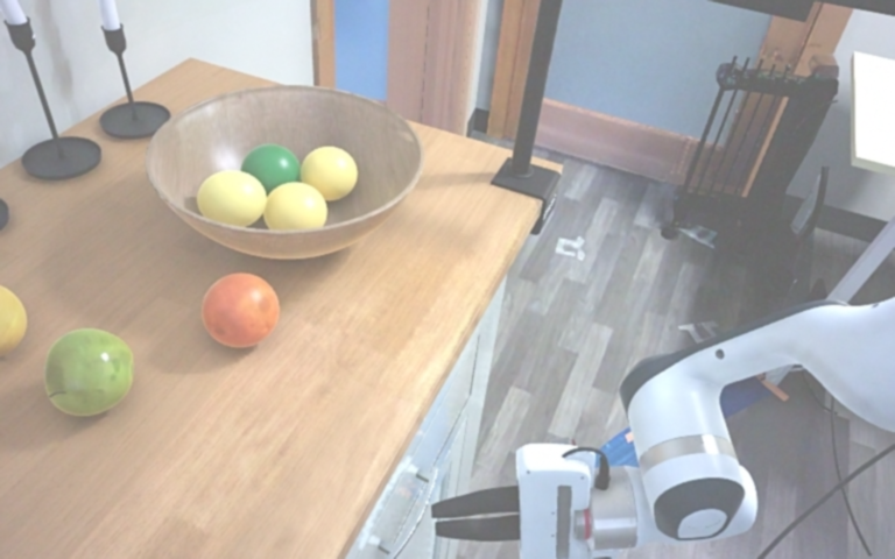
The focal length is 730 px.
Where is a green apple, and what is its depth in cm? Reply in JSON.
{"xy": [74, 372], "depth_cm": 68.0}
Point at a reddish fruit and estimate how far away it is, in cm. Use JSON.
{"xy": [249, 310], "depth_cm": 76.9}
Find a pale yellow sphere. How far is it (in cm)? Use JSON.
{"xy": [328, 162], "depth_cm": 95.4}
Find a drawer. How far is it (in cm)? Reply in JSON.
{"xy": [448, 416], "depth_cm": 94.1}
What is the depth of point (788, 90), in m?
2.157
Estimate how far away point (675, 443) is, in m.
0.720
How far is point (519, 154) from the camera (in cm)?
108.5
